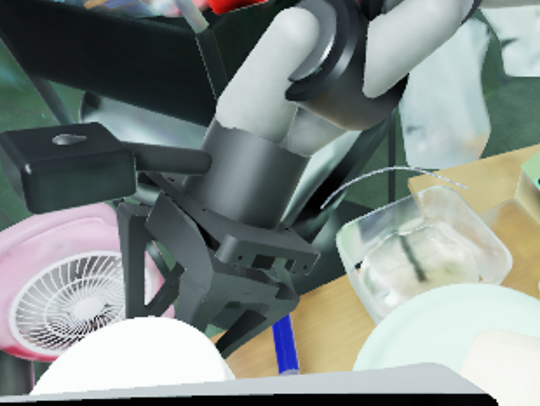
Is point <117, 377> further back in the scene than point <283, 185>?
Answer:
nope
Estimate the camera's range to point <63, 253>. (in cm) Number only.
Answer:
80.2
What's the distance from my viewpoint to point <178, 241>? (in cm) Number only.
Answer:
28.3
What depth does the camera see point <478, 105> at? (in cm) Number only.
Answer:
78.8
Estimate the distance between the camera and point <171, 223>. (in cm) Number only.
Answer:
29.0
